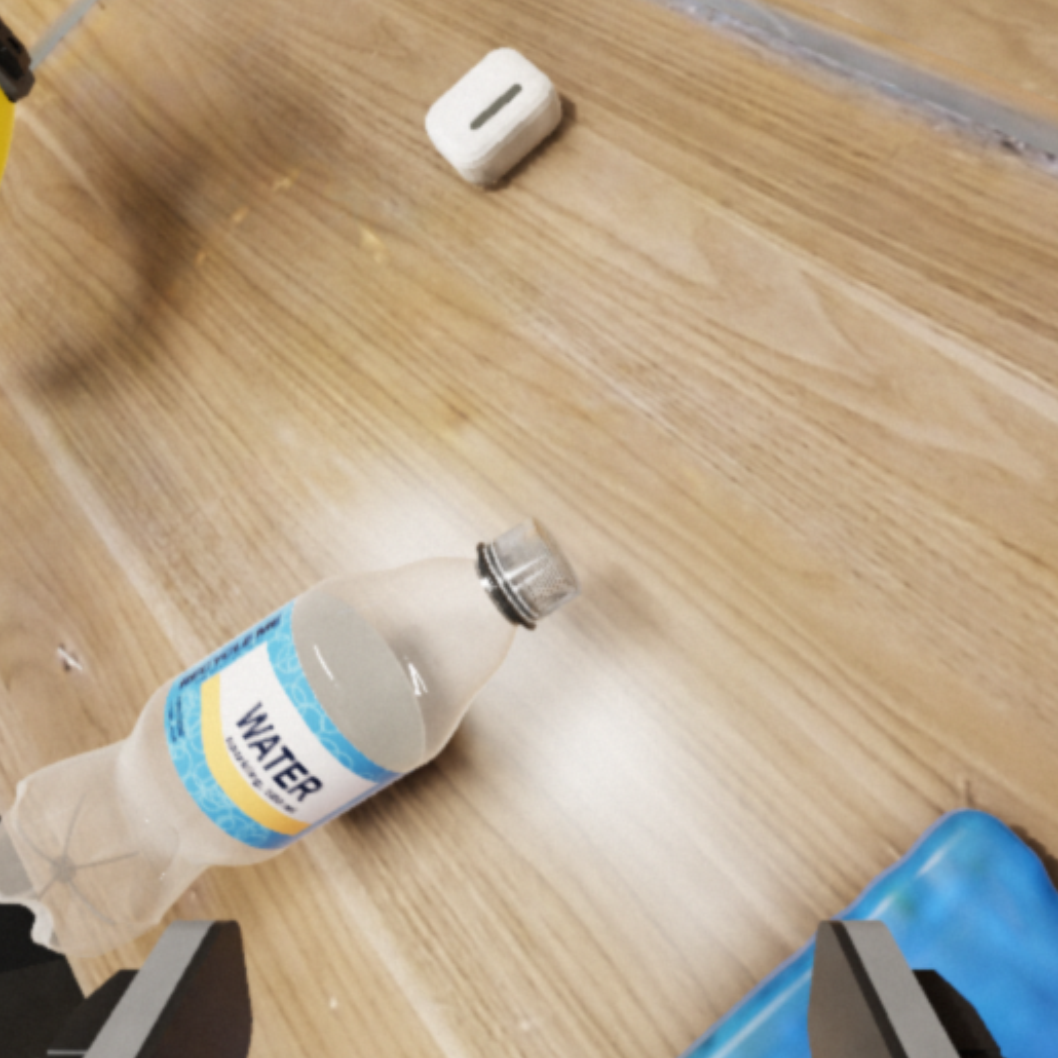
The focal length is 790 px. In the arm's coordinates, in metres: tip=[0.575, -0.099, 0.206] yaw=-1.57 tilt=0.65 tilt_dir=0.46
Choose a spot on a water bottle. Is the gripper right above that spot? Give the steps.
Water bottle: at (77, 855)
Going straight down, the gripper lands at: (708, 855)
Error right in the image: about -0.187 m
Error up in the image: about -0.001 m
Image right, in the arm's axes = (cos(yaw), sin(yaw)) = (cos(-1.57), sin(-1.57)) = (0.001, -1.000)
Image up, in the arm's axes = (-sin(yaw), cos(yaw)) = (1.000, 0.001)
Move = error right * image right + error up * image up = -0.187 * (0.001, -1.000) + (-0.001) * (1.000, 0.001) = (-0.001, 0.187) m
New position = tip + move = (0.575, -0.099) + (-0.001, 0.187) = (0.574, 0.088) m
Length of the move = sqrt((-0.001)^2 + 0.187^2) = 0.187 m
Lined up (within 0.02 m)? 0.187 >= 0.02, so no
